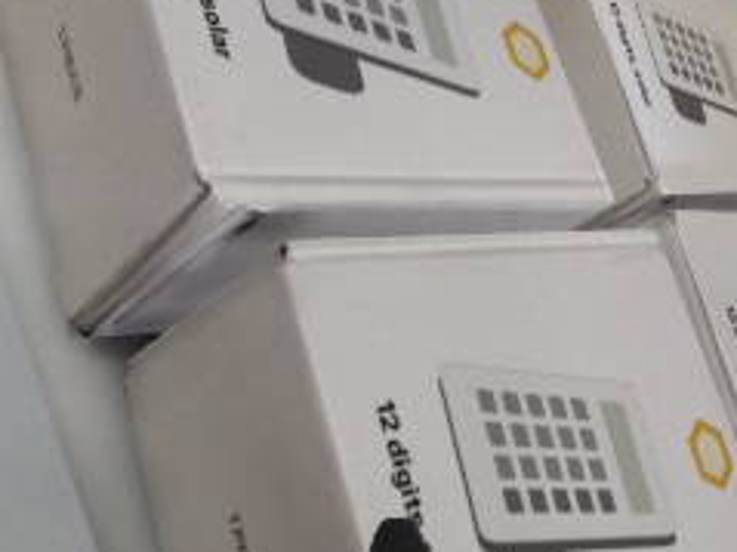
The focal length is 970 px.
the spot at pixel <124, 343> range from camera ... 28.5 centimeters
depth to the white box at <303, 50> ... 25.1 centimeters
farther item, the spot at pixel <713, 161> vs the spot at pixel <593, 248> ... The spot at pixel <713, 161>
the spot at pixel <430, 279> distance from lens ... 24.4 centimeters
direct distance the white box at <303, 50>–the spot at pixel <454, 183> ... 5.4 centimeters
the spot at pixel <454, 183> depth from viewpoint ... 26.7 centimeters
